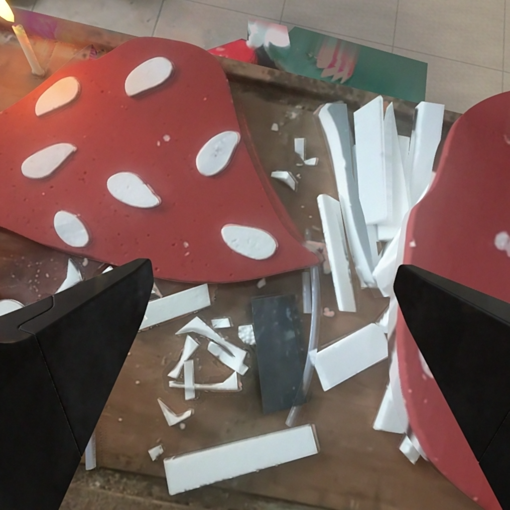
Specify the displacement of the fingertips to the dark rectangular slab at (281,389), resolved along the gripper's left-right, up-down and forward-back axes.
Options: right 0.020 meters, down 0.207 meters, forward 0.123 meters | right 0.020 meters, up 0.207 meters, forward 0.123 meters
right 0.020 meters, down 0.207 meters, forward 0.123 meters
Which is closer to the gripper's jaws: pixel (193,477), or the short white bar at (170,310)?
Options: the short white bar at (170,310) | pixel (193,477)
the short white bar at (170,310)
What would it take, sideways and vertically, for the arm to point at pixel (440,469)?
Options: right 0.143 meters, up 0.211 meters | left 0.143 meters, down 0.211 meters | right 0.143 meters, down 0.211 meters | left 0.143 meters, up 0.211 meters
right 0.143 meters, down 0.211 meters
